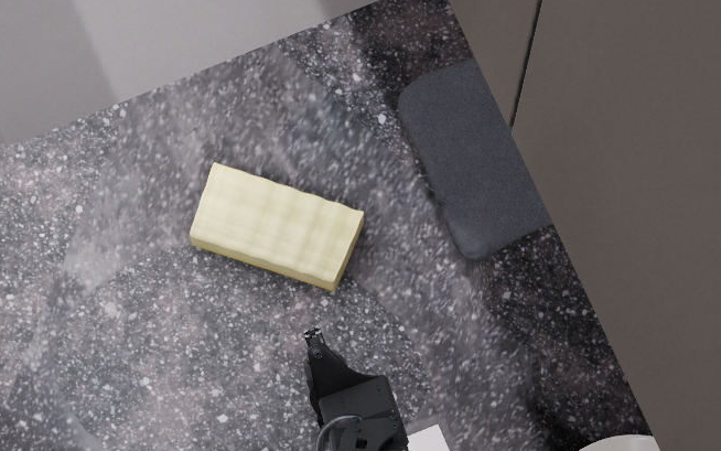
The distance separating the surface at (562, 30) and the yellow sponge seen at (272, 221) is roughly 0.7 meters.
The distance of the surface at (421, 148) from the surface at (606, 229) is about 0.7 meters.
The estimated depth of the yellow sponge seen at (272, 221) from the camera is 1.9 meters.
The z-distance from the camera to the surface at (606, 229) is 1.2 meters.
The direct distance between the surface at (50, 304) and the surface at (404, 65) works out to 0.3 meters.
Given the surface at (562, 30) and the surface at (139, 387), the farther one from the lens is the surface at (139, 387).
Seen from the camera, the surface at (421, 148) lies at a depth of 1.9 meters.
